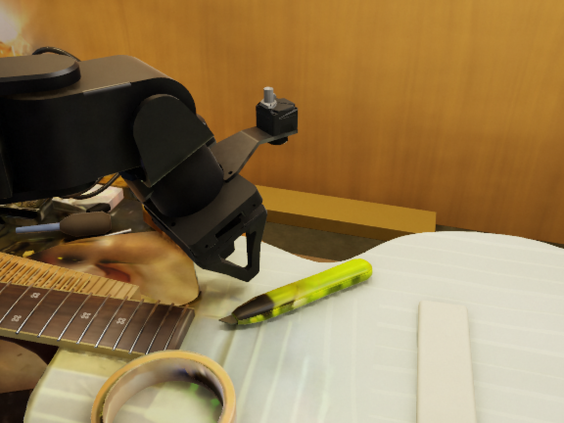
Q: depth from camera for the spot at pixel [344, 412]
A rough figure will do.
A: 41 cm
Q: Estimate depth: the masking tape roll at pixel [144, 376]. A rough figure will do.
A: 42 cm
Q: In this picture, how far from the camera is the spot at pixel [377, 218]? A rough figure will do.
A: 78 cm
Q: distance from camera to the spot at pixel [546, 340]? A rough figure will do.
A: 47 cm
Q: Figure out whether the spot at pixel [52, 418] or the spot at pixel [325, 320] is nearer the camera.
A: the spot at pixel [52, 418]
Q: Depth to the spot at pixel [275, 332], please. A rough figure will do.
A: 47 cm
Q: Roughly how far is the spot at pixel [275, 332] from the masking tape roll at pixel [144, 376] in the actual scene? A rough figure will do.
A: 11 cm
Q: How far does the spot at pixel [245, 135] lie from the point of view of this shot? A rough figure will do.
A: 46 cm
